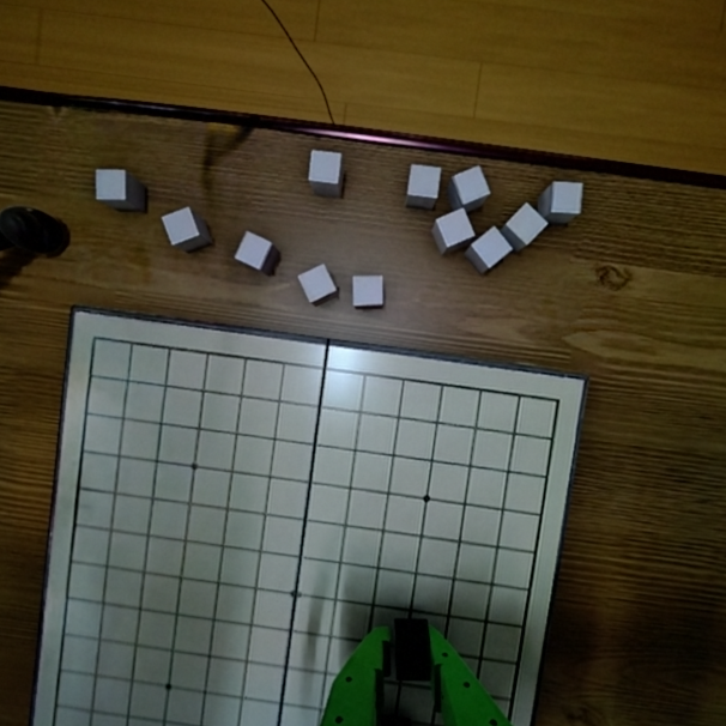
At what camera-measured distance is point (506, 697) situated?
112 mm

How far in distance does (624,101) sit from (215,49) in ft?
3.643

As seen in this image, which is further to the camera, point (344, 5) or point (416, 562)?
point (344, 5)

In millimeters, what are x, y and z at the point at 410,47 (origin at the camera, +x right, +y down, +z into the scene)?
(131, -845, 868)

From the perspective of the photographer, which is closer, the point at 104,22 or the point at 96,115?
the point at 96,115

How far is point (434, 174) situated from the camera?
117 millimetres

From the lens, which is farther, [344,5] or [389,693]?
[344,5]

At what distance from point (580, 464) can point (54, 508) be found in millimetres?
203

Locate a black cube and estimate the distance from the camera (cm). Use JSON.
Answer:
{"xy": [412, 665], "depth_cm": 9.4}

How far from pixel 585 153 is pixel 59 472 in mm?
1184

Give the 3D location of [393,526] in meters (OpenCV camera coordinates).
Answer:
(0.012, 0.060, 0.113)

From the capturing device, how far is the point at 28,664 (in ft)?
0.447

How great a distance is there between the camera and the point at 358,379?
4.46 inches

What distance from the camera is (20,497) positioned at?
13.6 centimetres

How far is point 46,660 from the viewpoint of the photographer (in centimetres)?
11.9

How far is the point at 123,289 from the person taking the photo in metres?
0.133

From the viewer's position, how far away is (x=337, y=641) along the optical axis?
11.4cm

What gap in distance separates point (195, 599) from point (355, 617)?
5.9 centimetres

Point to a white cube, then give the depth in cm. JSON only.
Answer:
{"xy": [364, 291], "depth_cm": 11.8}
